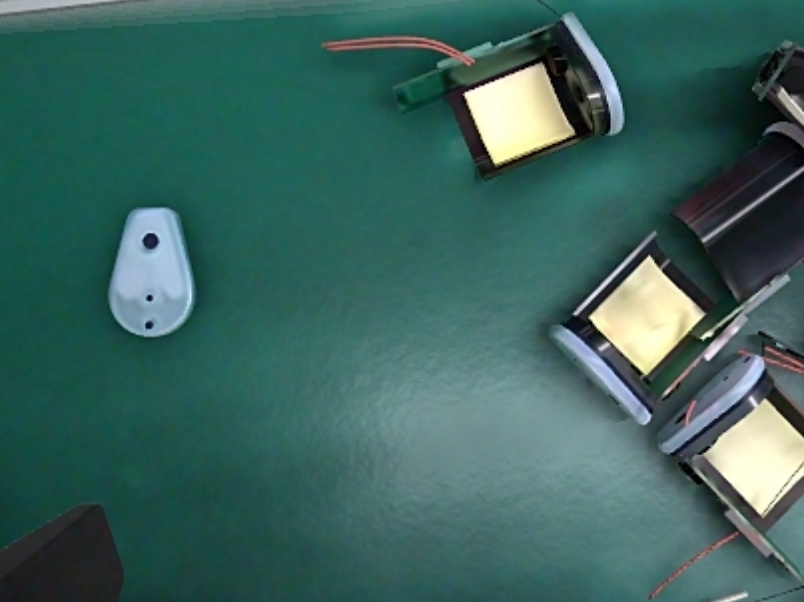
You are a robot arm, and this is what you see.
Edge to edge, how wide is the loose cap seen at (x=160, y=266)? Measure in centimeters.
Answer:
around 2.2 centimeters
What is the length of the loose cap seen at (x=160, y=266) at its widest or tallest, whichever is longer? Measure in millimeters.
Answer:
around 36 millimeters
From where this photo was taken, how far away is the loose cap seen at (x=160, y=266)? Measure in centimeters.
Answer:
around 21.7 centimeters
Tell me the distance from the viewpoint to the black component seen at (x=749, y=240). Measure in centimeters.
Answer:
around 20.7 centimeters
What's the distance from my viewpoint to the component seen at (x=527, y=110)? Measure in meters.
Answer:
around 0.223 meters
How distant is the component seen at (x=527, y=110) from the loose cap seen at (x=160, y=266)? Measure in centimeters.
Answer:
around 11.2 centimeters
